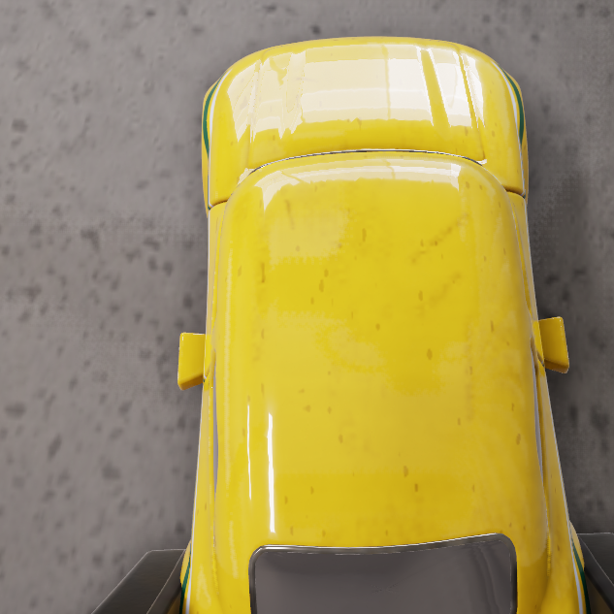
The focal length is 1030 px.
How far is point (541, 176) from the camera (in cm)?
16.5
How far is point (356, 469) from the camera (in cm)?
9.9
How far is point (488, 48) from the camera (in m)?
0.17
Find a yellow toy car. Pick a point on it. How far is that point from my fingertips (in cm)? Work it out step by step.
Where the fingertips would meet: pixel (384, 608), depth ≈ 12.7 cm
Yellow toy car: pixel (374, 425), depth ≈ 10.0 cm
Ahead = object depth - fingertip depth = 10.0 - 12.7 = -2.7 cm
Right of the fingertips ≈ 0.0 cm
Down from the fingertips ≈ -2.5 cm
Total distance = √(ahead² + right² + down²) = √((-2.7)² + 0.0² + (-2.5)²) = 3.7 cm
